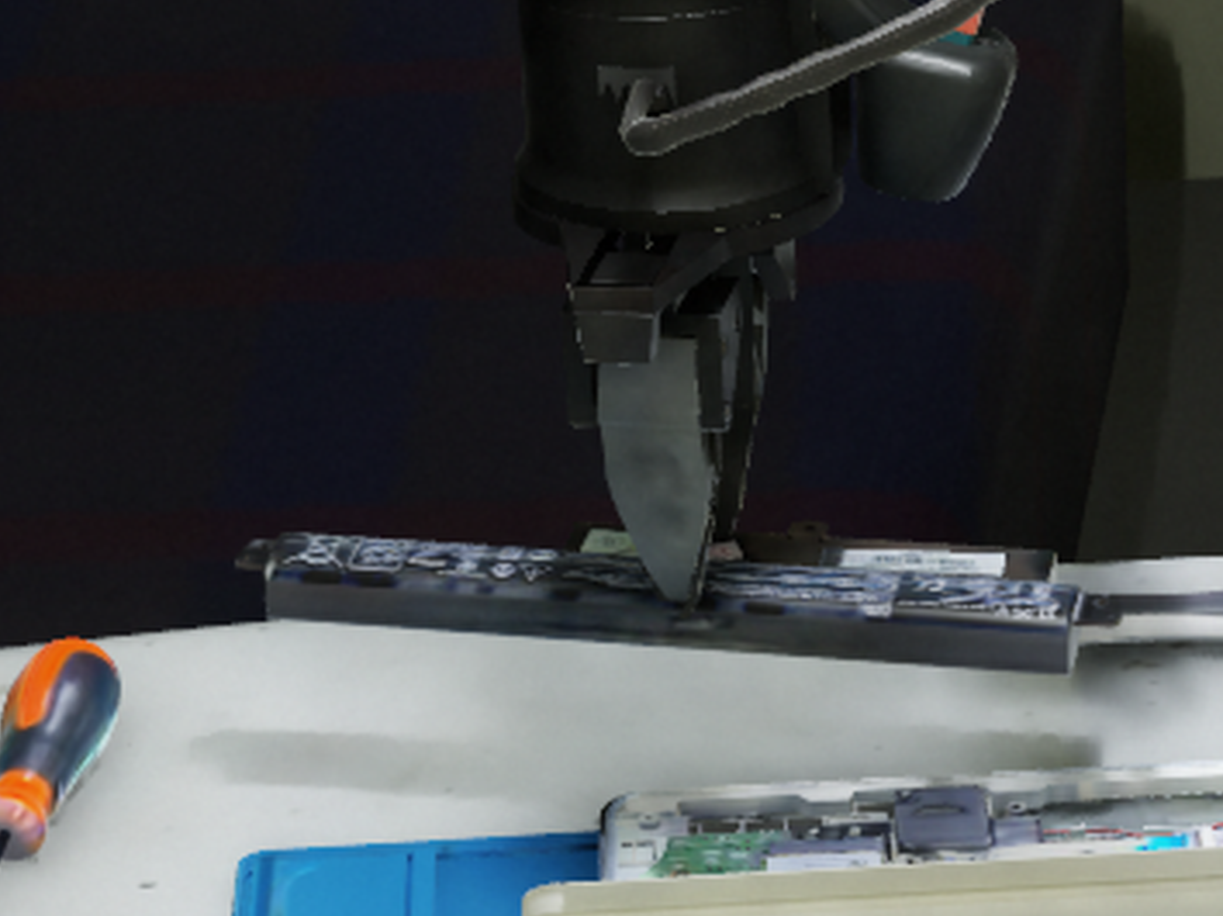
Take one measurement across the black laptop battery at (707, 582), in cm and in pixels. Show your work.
True size ≈ 22.5 cm
Endpoints: (242, 550), (1122, 612)
Apparent size = √((1122 − 242)² + (612 − 550)²) = 882 px
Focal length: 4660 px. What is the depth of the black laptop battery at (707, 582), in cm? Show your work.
Depth = focal length × true size / apparent size = 4660 × 22.5 / 882 = 118.9 cm
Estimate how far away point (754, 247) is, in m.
1.097
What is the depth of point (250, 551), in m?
1.195
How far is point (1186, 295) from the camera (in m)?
3.041
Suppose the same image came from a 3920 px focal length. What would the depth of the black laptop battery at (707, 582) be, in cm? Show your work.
Depth = focal length × true size / apparent size = 3920 × 22.5 / 882 = 100.0 cm
